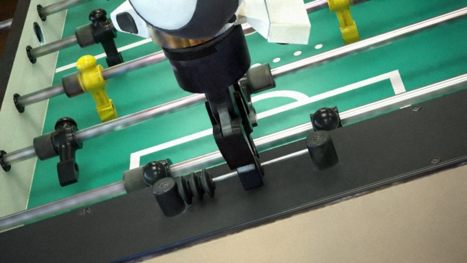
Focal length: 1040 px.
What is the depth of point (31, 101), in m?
1.501
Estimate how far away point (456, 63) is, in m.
1.355
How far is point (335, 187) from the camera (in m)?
1.027
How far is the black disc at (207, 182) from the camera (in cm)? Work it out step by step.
True size: about 3.1 cm
Edges: (203, 168), (212, 197)
Size in the image = sqrt((212 - 203)^2 + (197 - 168)^2) = 30 px
Depth = focal length * true size / size in the image = 1040 * 3.1 / 30 = 107.5 cm
